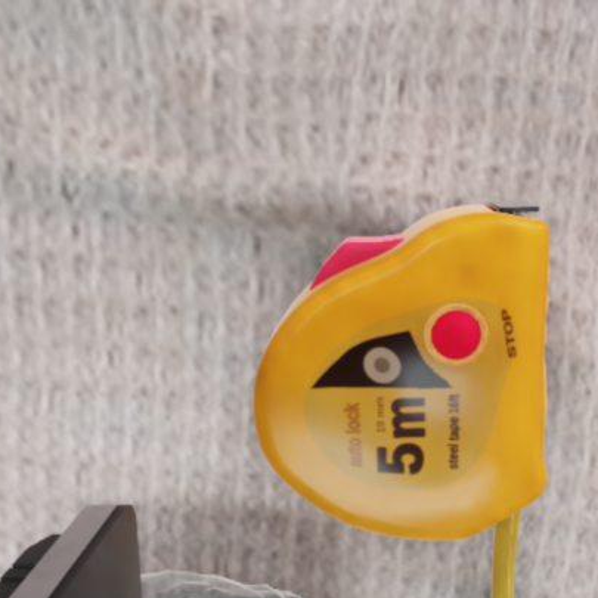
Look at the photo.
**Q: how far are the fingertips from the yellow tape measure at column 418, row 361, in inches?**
1.9 inches

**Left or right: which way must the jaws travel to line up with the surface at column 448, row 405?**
right

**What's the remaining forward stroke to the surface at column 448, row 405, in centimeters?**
4.2 centimeters

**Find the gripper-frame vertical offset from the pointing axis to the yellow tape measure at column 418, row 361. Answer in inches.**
0.9 inches up

